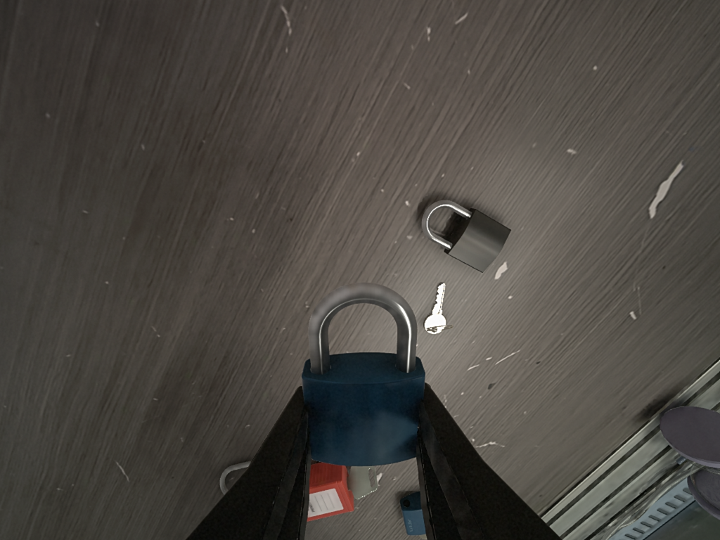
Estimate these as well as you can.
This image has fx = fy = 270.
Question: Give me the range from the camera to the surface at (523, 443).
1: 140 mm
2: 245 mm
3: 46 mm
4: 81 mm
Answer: 2

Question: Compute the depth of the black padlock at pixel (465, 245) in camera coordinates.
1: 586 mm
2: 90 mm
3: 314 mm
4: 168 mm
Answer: 4

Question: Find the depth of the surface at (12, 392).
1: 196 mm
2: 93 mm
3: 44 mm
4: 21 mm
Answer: 1

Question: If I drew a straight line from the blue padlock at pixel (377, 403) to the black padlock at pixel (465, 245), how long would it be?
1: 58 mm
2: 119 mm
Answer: 2

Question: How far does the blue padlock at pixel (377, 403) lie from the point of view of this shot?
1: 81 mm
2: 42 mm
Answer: 1

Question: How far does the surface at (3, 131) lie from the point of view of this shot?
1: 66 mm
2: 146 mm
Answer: 2

